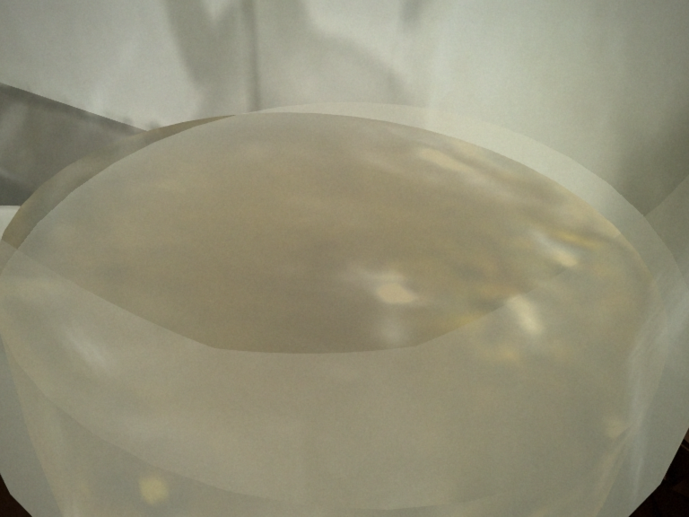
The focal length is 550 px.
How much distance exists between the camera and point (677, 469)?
1.82 inches

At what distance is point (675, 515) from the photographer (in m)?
0.046

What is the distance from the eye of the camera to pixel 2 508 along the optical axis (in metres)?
0.053

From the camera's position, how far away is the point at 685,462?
0.045 metres

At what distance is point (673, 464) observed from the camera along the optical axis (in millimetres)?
47

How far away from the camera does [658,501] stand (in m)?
0.048

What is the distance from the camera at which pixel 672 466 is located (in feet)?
0.154

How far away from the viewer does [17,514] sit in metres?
0.056
